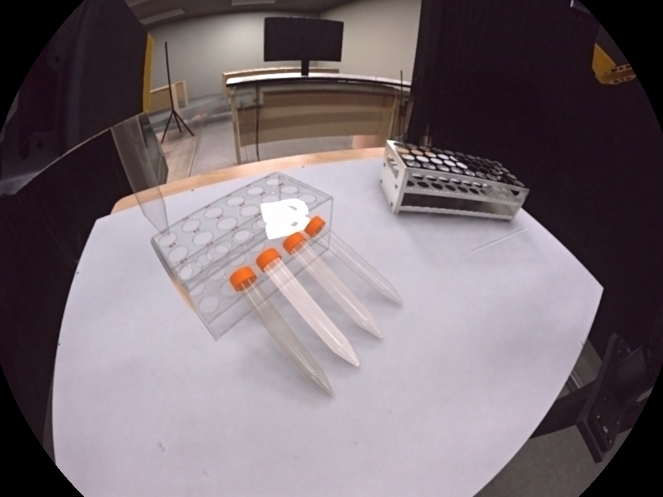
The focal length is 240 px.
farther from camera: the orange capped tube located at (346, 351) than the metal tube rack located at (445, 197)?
No.
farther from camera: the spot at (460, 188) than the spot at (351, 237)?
Yes.
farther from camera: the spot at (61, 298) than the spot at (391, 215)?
Yes.
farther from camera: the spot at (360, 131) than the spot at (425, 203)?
Yes.
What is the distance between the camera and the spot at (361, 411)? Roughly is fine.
That's 6 inches.
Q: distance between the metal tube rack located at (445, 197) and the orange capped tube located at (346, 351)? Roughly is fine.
Somewhere around 12 inches.
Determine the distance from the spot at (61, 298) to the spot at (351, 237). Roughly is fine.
50 inches
